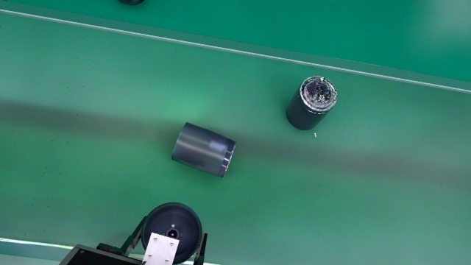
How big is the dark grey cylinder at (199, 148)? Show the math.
Real span ≈ 9.1 cm
Opposite edges: (176, 140), (230, 160)
Span in the image = √((230 − 176)² + (160 − 140)²) = 58 px
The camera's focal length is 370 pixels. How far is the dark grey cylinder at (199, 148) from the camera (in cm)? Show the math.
Depth = focal length × real span / span in the image = 370 × 9.1 / 58 = 58.1 cm
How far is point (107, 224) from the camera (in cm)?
59.7
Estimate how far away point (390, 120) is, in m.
0.725
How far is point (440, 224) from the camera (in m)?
0.668
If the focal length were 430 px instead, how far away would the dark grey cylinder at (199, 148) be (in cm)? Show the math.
Depth = focal length × real span / span in the image = 430 × 9.1 / 58 = 67.5 cm
